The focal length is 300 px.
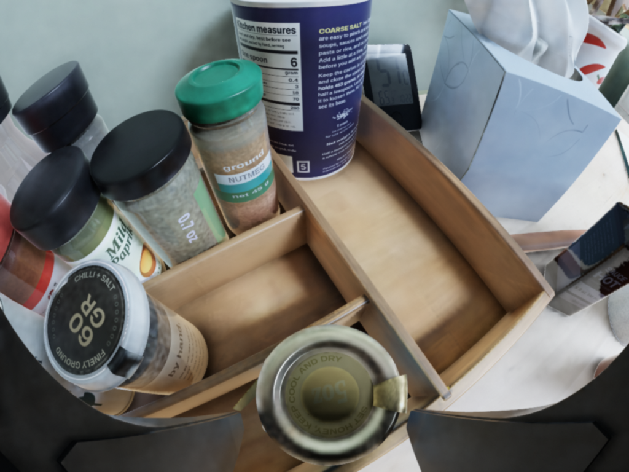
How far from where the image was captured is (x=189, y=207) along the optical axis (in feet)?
0.446

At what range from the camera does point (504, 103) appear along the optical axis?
0.443 feet

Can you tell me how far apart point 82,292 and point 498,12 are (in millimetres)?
272

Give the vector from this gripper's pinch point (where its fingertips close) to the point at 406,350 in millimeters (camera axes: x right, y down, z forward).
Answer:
(39, -21, 27)

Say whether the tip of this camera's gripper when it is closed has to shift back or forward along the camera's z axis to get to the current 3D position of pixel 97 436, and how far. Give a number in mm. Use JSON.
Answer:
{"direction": "back", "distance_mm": 73}

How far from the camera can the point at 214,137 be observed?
127 millimetres

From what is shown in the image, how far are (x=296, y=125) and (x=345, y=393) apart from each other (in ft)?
0.522

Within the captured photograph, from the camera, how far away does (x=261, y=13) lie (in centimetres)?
12.2

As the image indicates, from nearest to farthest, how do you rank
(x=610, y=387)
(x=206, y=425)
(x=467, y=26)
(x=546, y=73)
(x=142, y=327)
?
(x=610, y=387) → (x=206, y=425) → (x=142, y=327) → (x=546, y=73) → (x=467, y=26)

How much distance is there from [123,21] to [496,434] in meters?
0.283

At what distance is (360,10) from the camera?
0.128m

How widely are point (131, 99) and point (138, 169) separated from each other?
0.154 meters

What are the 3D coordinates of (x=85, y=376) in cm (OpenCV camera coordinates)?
(-8.4, 5.1, 7.8)

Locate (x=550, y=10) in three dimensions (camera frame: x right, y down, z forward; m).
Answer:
(0.156, -0.150, 0.112)

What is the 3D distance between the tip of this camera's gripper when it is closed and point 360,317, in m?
0.076

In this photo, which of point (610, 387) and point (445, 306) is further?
point (445, 306)

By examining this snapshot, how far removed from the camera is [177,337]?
0.127 m

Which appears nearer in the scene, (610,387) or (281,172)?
(610,387)

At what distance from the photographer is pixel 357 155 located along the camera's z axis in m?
0.251

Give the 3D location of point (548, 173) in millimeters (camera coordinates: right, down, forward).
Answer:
(176, -47, 172)

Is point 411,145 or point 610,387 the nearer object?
point 610,387

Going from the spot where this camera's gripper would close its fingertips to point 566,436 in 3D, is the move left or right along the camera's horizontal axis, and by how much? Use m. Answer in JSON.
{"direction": "right", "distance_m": 0.037}

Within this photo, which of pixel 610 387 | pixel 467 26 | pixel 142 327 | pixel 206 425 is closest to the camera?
pixel 610 387

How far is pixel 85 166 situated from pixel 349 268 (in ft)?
0.450

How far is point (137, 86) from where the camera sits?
0.193 meters

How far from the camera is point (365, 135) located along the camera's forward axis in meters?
0.245

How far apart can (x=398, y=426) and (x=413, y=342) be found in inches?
1.59
